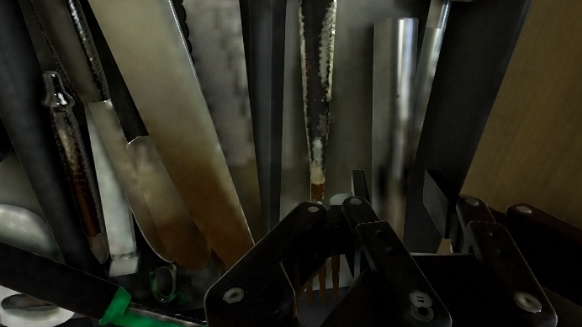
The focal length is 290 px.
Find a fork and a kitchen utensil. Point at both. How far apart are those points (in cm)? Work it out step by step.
Fork: pixel (319, 18), depth ~ 14.4 cm
Kitchen utensil: pixel (388, 68), depth ~ 14.3 cm
Difference in the image plane ~ 4.3 cm
Depth difference = 14.4 - 14.3 = 0.1 cm
Distance = sqrt(difference in the image plane**2 + depth difference**2) = sqrt(4.3**2 + 0.1**2) = 4.3 cm
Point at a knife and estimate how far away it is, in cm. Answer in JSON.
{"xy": [171, 118], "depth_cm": 13.3}
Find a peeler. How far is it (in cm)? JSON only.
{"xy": [26, 267], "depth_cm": 15.5}
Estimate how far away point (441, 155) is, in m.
0.171
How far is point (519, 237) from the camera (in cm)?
11.5
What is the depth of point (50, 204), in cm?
15.3
